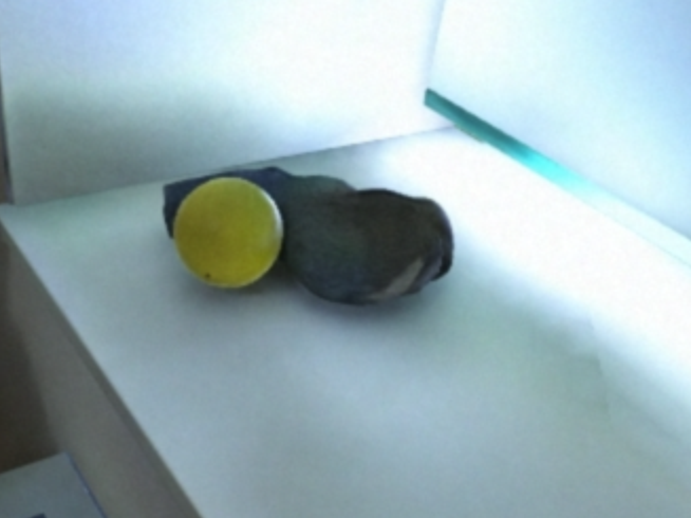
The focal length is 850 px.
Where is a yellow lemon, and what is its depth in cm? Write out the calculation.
Pixel: (237, 229)
Opposite edges: (190, 194), (266, 270)
Size in the image = sqrt((266 - 190)^2 + (270 - 194)^2) = 107 px
Physical size ≈ 6.6 cm
Distance = focal length * physical size / size in the image = 850 * 6.6 / 107 = 52.4 cm
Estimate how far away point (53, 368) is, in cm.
61.8
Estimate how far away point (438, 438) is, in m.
0.465
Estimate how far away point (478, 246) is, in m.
0.642
